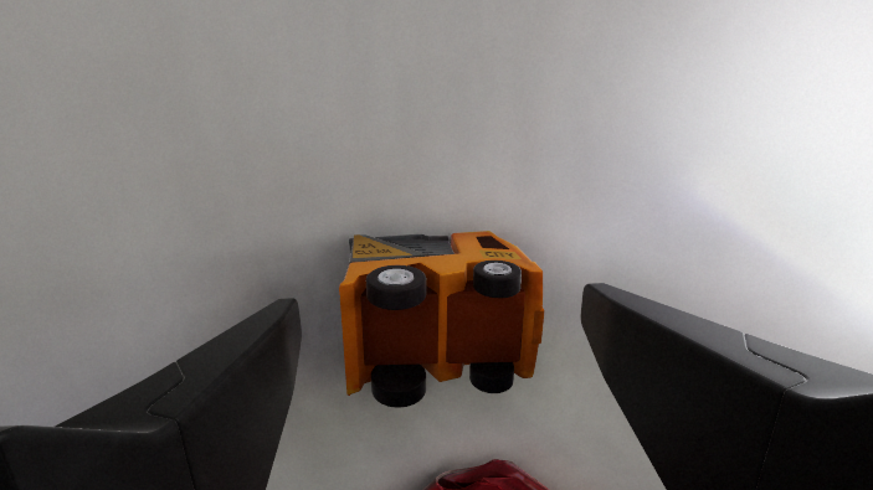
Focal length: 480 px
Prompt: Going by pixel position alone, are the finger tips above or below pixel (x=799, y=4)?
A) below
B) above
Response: A

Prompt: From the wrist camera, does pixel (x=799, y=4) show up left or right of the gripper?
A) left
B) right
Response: B

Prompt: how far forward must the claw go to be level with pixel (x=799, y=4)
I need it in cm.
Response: 1.7cm

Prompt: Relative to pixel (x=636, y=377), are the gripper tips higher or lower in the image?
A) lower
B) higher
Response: B

